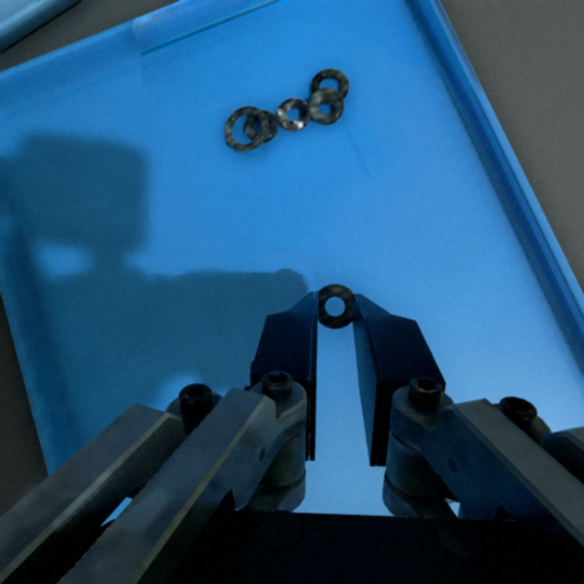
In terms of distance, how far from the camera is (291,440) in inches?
2.69

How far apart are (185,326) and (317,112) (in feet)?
0.340

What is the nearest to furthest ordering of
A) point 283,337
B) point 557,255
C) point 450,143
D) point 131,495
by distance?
point 131,495 → point 283,337 → point 557,255 → point 450,143

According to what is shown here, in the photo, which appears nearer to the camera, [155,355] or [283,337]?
[283,337]

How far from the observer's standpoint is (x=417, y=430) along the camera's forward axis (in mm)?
64

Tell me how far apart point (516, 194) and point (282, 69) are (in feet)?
0.363

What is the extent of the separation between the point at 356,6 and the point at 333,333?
144 millimetres

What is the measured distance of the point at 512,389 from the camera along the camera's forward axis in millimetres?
156

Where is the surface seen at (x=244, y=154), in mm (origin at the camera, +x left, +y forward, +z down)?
(20, 175, -58)

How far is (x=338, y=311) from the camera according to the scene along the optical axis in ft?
0.537

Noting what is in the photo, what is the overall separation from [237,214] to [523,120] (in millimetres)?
126

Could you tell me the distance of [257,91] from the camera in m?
0.179

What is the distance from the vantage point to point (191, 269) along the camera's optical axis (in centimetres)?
16.9

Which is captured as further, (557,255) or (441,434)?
(557,255)

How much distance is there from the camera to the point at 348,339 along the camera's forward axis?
16.2 centimetres

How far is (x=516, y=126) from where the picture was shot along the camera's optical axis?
0.173 meters

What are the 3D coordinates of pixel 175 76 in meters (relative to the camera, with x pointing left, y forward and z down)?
(0.051, 0.182, -0.095)
